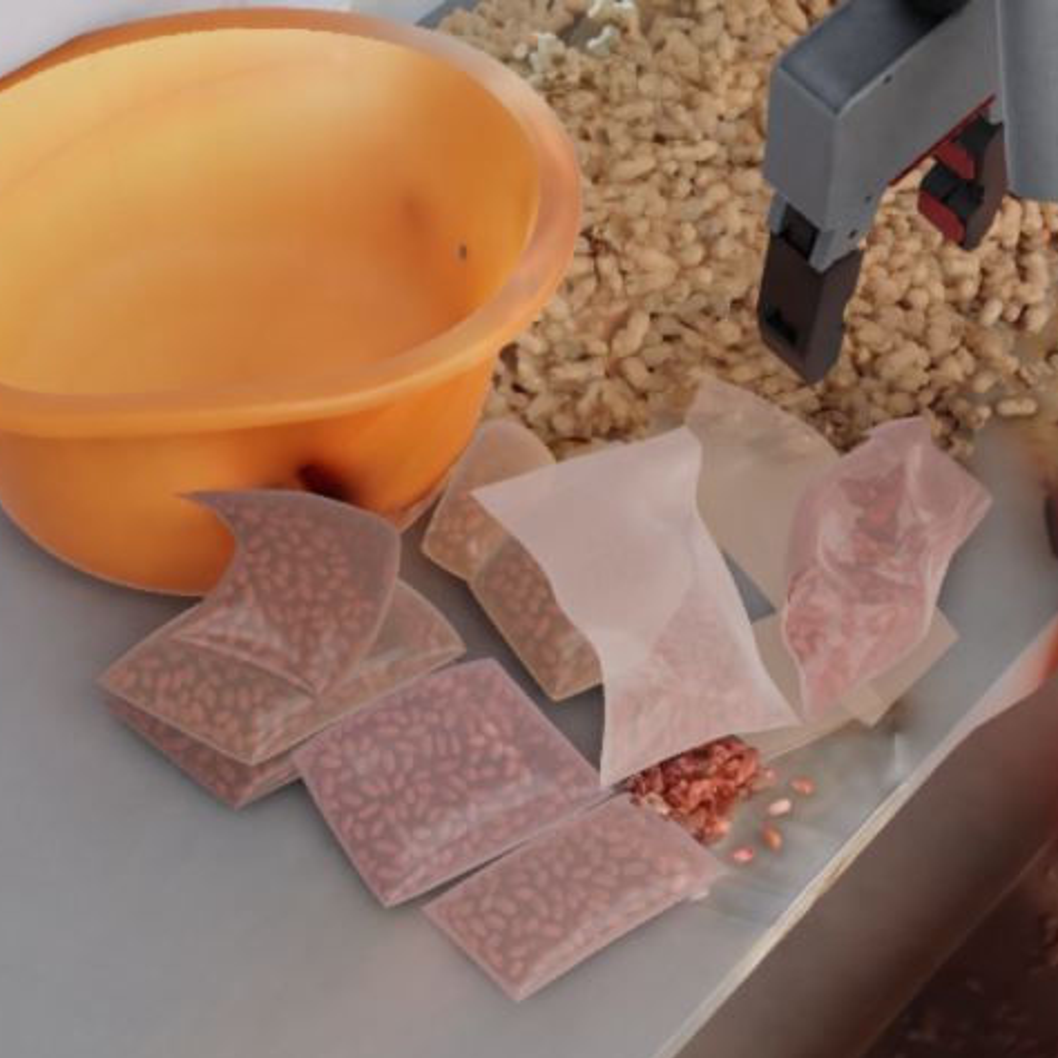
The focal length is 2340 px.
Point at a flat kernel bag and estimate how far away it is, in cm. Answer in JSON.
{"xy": [501, 914], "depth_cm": 140.0}
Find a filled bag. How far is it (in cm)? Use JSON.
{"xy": [304, 612], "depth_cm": 143.2}
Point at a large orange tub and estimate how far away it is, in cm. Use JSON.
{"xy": [155, 311], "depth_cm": 178.7}
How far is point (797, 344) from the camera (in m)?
1.309
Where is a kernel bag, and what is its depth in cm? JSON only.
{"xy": [425, 780], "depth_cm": 143.2}
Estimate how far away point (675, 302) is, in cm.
170.4
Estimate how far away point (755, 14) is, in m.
1.792
